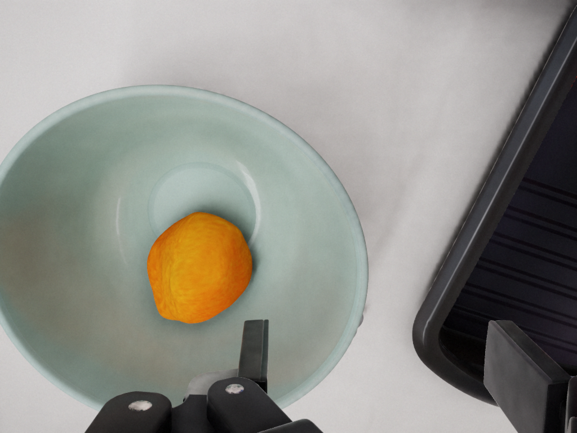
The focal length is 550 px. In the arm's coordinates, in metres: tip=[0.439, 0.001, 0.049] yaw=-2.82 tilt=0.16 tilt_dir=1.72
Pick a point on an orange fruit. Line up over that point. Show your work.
Orange fruit: pixel (184, 286)
Spot straight below the gripper: (356, 245)
Error right in the image ≈ -0.080 m
Error up in the image ≈ -0.038 m
Image right, in the arm's axes = (cos(yaw), sin(yaw)) = (cos(-2.82), sin(-2.82)) = (-0.949, -0.316)
Image up, in the arm's axes = (-sin(yaw), cos(yaw)) = (0.316, -0.949)
Move = error right × image right + error up × image up = -0.080 × (-0.949, -0.316) + (-0.038) × (0.316, -0.949) = (0.064, 0.061) m
New position = tip + move = (0.439, 0.001) + (0.064, 0.061) = (0.503, 0.062) m
Distance to move = √(0.064² + 0.061²) = 0.088 m
Lined up to begin with (within 0.02 m)? 0.088 ≥ 0.02, so no
